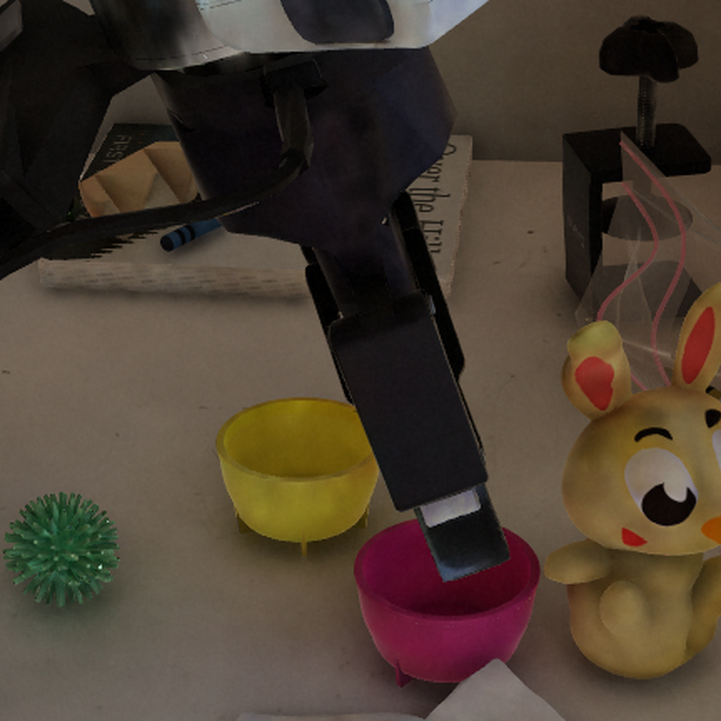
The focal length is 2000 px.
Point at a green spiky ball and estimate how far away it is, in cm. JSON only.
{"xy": [79, 549], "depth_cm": 66.1}
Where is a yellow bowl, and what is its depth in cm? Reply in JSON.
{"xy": [286, 493], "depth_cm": 68.5}
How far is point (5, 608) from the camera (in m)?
0.68
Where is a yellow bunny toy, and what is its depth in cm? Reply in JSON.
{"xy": [628, 578], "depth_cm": 61.8}
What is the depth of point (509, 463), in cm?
76.0
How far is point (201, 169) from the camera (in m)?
0.54
